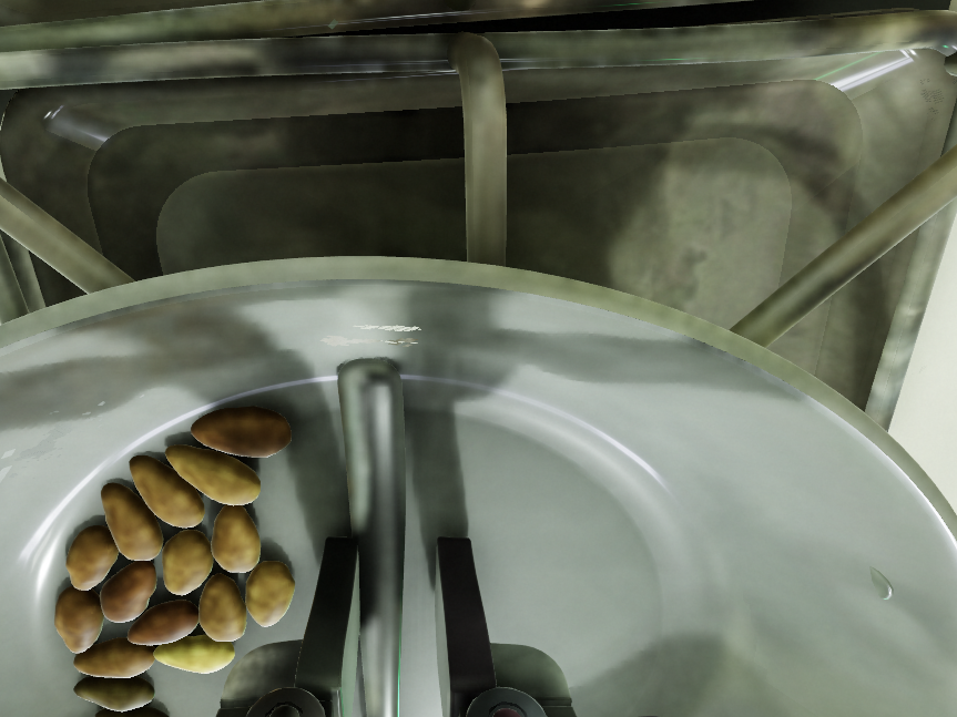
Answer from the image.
> Is the point at (842, 374) within a radius of 10 inches around the gripper fingertips?
Yes
> how far to the point at (856, 93) from the fingertips
Answer in inches. Digits only.
5.9
